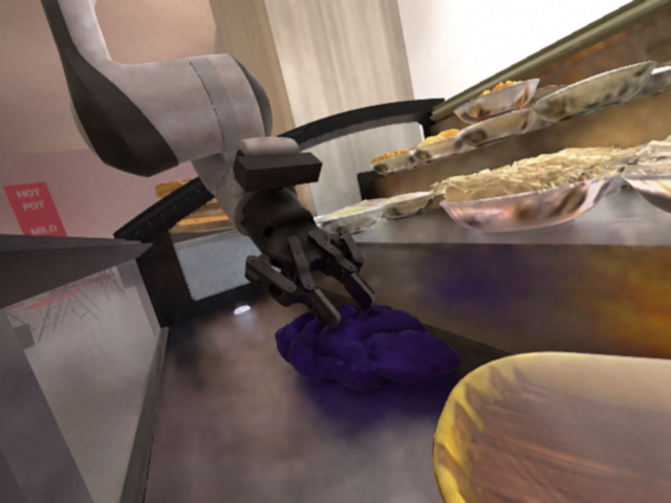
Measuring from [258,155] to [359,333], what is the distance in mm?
206

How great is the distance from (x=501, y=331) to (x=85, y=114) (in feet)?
1.337

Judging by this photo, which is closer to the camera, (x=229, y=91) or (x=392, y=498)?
(x=392, y=498)

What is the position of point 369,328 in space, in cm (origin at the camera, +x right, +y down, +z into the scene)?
(3.4, 7.4, 27.4)

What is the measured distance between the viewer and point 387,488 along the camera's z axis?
0.159 m

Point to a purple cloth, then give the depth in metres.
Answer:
(304, 344), 0.278 metres

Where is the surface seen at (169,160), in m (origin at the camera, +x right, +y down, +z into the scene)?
(-0.169, -0.094, 0.311)

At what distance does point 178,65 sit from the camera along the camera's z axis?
29.4 cm

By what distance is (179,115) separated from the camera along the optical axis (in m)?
0.290

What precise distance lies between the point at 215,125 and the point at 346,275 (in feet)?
0.687

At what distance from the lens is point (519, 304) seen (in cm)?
22.2

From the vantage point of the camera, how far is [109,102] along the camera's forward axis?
262mm

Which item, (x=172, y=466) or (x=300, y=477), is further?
(x=172, y=466)

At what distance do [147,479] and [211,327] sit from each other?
12.49 inches

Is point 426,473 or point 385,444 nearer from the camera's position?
point 426,473

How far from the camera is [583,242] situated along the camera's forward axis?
0.176 meters

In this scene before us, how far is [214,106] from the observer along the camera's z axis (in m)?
0.303

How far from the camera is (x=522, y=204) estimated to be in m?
0.200
